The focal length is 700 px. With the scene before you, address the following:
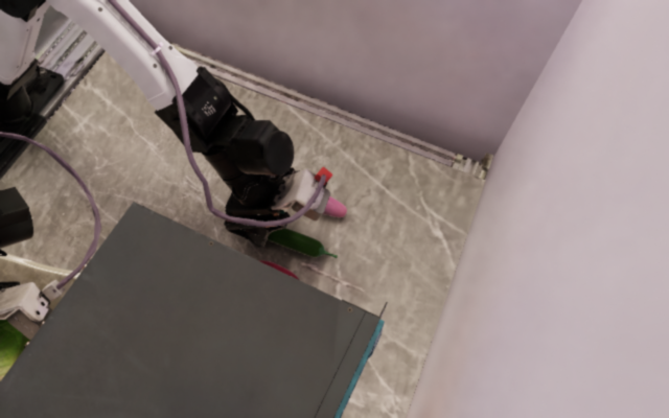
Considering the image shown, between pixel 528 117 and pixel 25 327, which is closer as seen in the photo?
pixel 25 327

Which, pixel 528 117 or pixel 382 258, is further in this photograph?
pixel 382 258

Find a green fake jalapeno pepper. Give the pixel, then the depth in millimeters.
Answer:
(285, 235), 1058 millimeters

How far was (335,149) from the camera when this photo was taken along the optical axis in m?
1.185

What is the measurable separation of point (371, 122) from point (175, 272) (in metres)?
0.638

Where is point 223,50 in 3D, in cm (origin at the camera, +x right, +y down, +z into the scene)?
(-20.5, -29.2, 128.8)

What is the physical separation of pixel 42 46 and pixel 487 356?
3.258 ft

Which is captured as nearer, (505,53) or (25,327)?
(25,327)

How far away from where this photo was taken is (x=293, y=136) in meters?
1.190

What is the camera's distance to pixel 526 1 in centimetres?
95.5

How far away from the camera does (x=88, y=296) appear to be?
2.197 feet

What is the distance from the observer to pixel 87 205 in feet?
3.532

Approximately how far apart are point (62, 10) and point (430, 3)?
507 millimetres

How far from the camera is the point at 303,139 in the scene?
1.189 m

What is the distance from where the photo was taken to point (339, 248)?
42.89 inches

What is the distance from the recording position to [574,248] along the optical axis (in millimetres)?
451

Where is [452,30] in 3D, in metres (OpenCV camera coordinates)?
(0.176, -0.267, 1.045)

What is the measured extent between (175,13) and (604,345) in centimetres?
109.7
